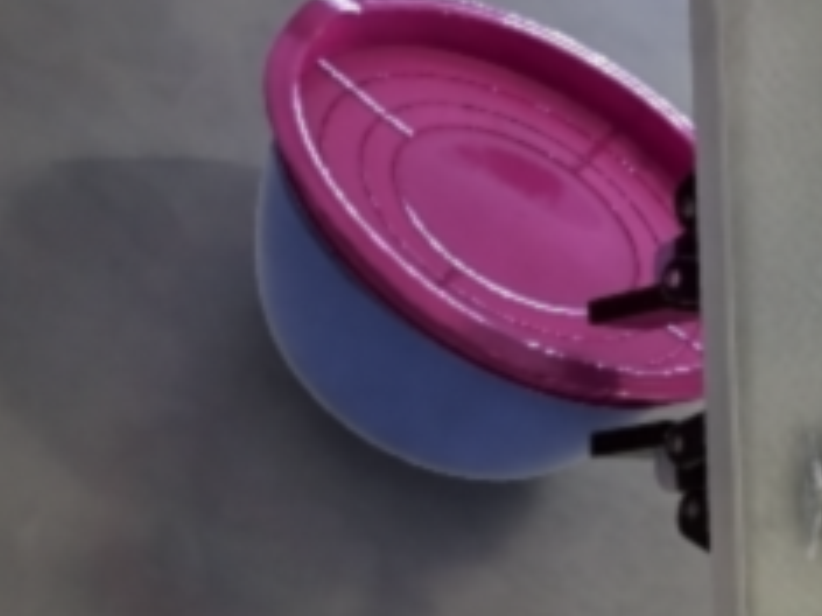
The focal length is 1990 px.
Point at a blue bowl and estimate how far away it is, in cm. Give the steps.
Location: (515, 435)
Edges: (255, 241), (566, 466)
Apparent span = sqrt((566 - 255)**2 + (466 - 241)**2) = 384 px
Real span ~ 11.4 cm
Depth = focal length * real span / apparent span = 1990 * 11.4 / 384 = 59.1 cm
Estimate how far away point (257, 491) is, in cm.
59.1
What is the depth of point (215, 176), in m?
0.68
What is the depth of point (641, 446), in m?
0.55
